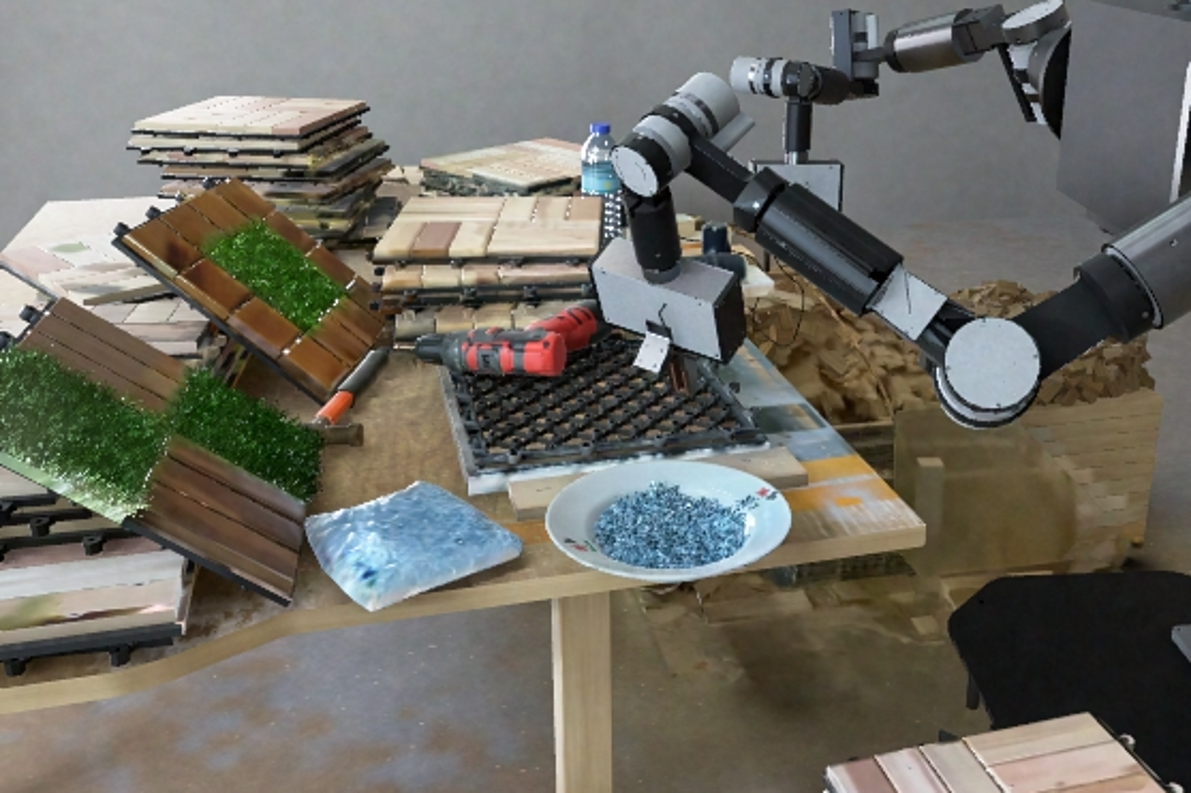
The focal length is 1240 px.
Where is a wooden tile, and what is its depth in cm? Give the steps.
Pixel: (439, 229)
Opposite edges: (384, 234), (602, 234)
Size in the image = 602 - 384 = 218 px
Actual size ≈ 29.0 cm
Depth = focal length · actual size / size in the image = 1240 · 29.0 / 218 = 165.0 cm
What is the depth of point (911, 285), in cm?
100.4
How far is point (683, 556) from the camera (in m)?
1.060
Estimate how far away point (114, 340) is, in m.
1.166
